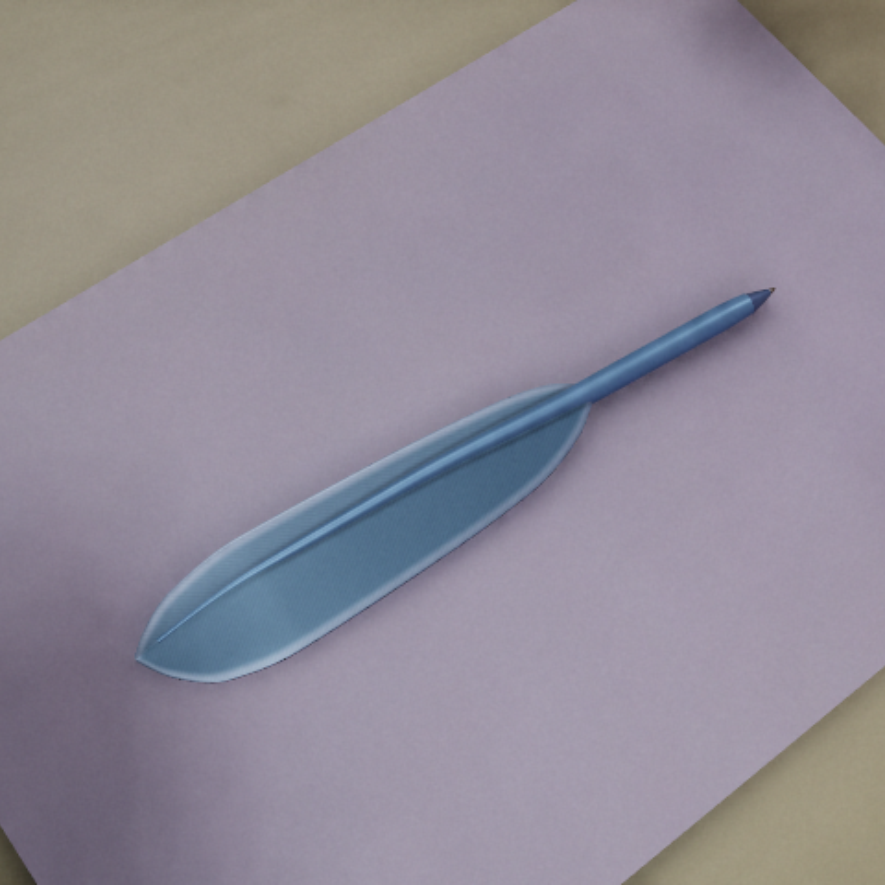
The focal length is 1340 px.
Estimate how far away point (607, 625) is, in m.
0.31
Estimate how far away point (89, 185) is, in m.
0.35
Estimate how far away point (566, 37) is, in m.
0.38
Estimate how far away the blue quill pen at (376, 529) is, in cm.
32.8
